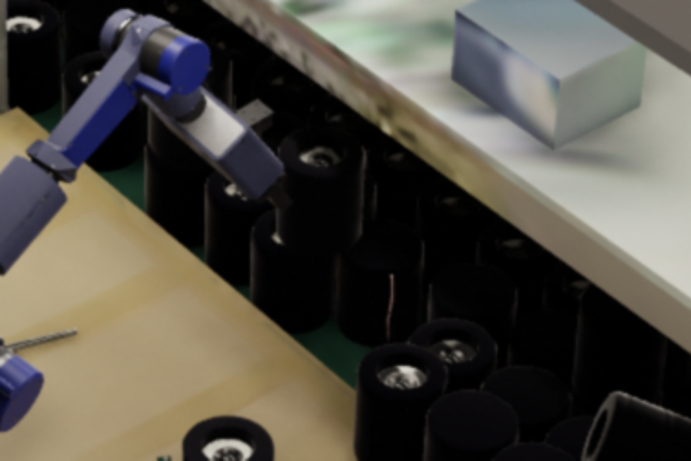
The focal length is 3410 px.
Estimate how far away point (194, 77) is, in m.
3.162
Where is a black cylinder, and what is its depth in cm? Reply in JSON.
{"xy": [382, 247], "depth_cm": 350.1}
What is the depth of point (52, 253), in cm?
361.4
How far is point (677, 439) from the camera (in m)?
3.094
